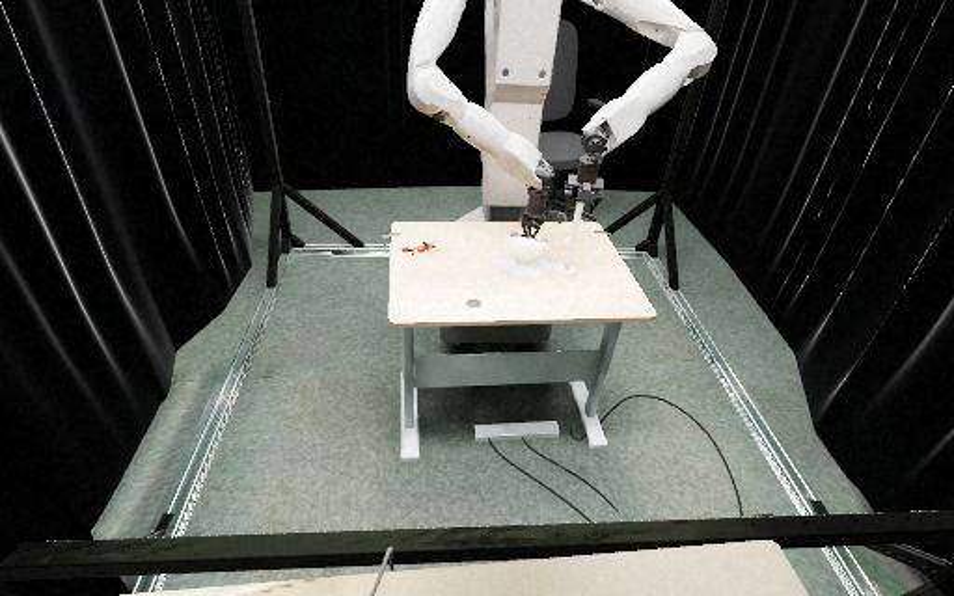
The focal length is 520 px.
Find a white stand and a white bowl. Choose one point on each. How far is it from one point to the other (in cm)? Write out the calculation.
White stand: at (539, 270), depth ≈ 170.2 cm
White bowl: at (533, 254), depth ≈ 166.5 cm
Gap in the image plane ≈ 5.6 cm
Depth gap = 170.2 - 166.5 = 3.7 cm
Straight-line distance = √(gap in the image plane² + depth gap²) = √(5.6² + 3.7²) = 6.7 cm
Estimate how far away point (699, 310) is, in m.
2.690
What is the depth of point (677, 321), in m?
2.603
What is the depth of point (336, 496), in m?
1.731
